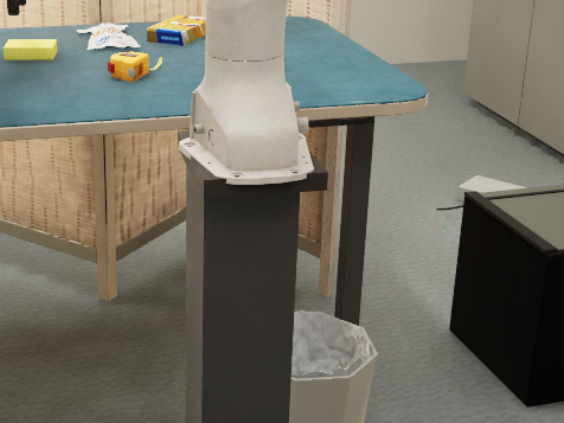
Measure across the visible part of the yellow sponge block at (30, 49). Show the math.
True size ≈ 10.3 cm
Opposite edges: (3, 49), (56, 49)
Apparent size = 56 - 3 = 53 px
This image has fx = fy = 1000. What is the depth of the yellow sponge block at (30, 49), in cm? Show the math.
Distance = focal length × true size / apparent size = 1000 × 10.3 / 53 = 194.3 cm
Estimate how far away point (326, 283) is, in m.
2.575
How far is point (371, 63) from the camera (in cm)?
197.1
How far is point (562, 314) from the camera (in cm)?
205.9
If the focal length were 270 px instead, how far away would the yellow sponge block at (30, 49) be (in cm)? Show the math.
Distance = focal length × true size / apparent size = 270 × 10.3 / 53 = 52.5 cm
